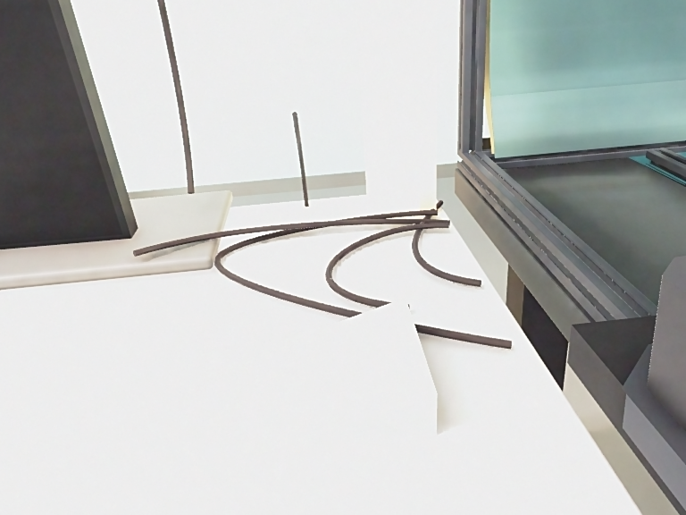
Query: Which is farther out, the point at x=610, y=404 or the desk cables at x=247, y=282? Answer in a sentence.
Result: Of the point at x=610, y=404 and the desk cables at x=247, y=282, the one with the larger depth is the desk cables at x=247, y=282.
Query: What's the depth to the point at x=625, y=321? Answer in a sentence.
Result: In this image, the depth of the point at x=625, y=321 is roughly 27.0 cm.
Query: Camera distance of the point at x=669, y=232? Answer in a sentence.
Result: The point at x=669, y=232 appears at a camera distance of 42.0 cm.
Query: Which has the larger depth value, the point at x=664, y=234 or the point at x=564, y=6? Answer in a sentence.
Result: Seen from the camera, of the point at x=664, y=234 and the point at x=564, y=6 the further one is the point at x=564, y=6.
Query: What's the depth to the point at x=74, y=176? Answer in a sentence.
Result: Judging by eye, the point at x=74, y=176 is 45.2 cm from the camera.
Query: please estimate depth for the point at x=470, y=50
Tell me briefly.
Result: The point at x=470, y=50 sits 52.7 cm from the camera.
